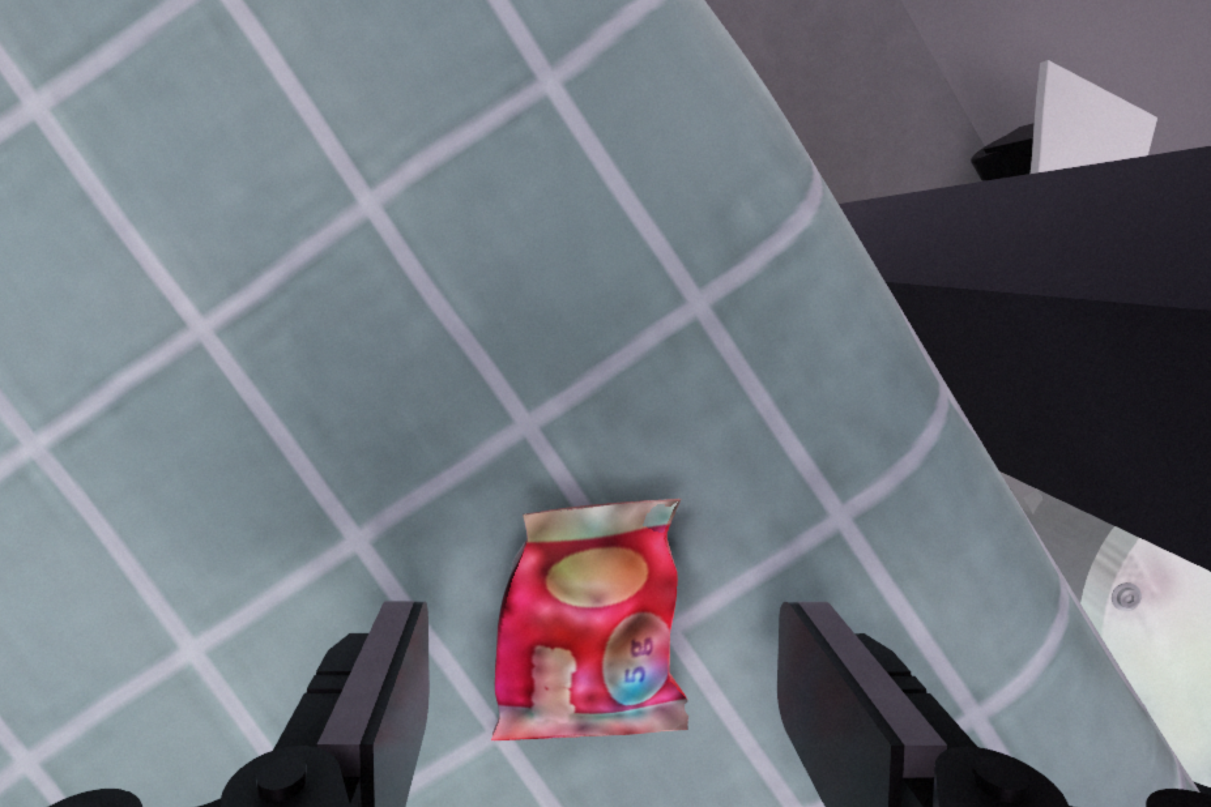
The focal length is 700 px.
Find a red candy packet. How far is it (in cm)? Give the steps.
Location: (601, 594)
Opposite edges: (497, 622), (672, 617)
Span in pixels = sqrt((672 - 497)^2 + (622 - 617)^2) = 175 px
Physical span: about 3.1 cm
Depth = focal length * physical span / span in pixels = 700 * 3.1 / 175 = 12.4 cm
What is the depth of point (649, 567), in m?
0.124
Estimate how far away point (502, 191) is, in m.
0.125
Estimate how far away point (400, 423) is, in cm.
13.0
